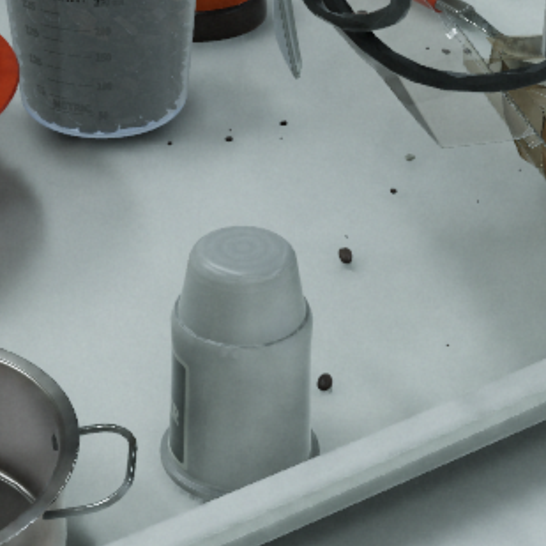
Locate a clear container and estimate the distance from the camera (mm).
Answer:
(92, 20), 577 mm

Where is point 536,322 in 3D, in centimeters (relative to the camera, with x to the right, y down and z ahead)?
(8.8, 1.6, 51.6)

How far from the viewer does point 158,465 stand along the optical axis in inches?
17.69

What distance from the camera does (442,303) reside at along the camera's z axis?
0.524 metres

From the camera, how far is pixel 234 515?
0.394 m

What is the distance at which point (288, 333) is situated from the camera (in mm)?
416

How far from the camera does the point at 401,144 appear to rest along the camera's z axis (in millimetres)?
621

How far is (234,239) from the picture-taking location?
419 mm

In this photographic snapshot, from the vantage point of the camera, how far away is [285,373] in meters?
0.419

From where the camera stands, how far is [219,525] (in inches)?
15.40

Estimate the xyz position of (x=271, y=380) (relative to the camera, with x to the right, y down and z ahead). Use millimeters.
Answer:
(0, 29, 418)

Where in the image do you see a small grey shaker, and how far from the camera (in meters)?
(219,423), 0.424 meters
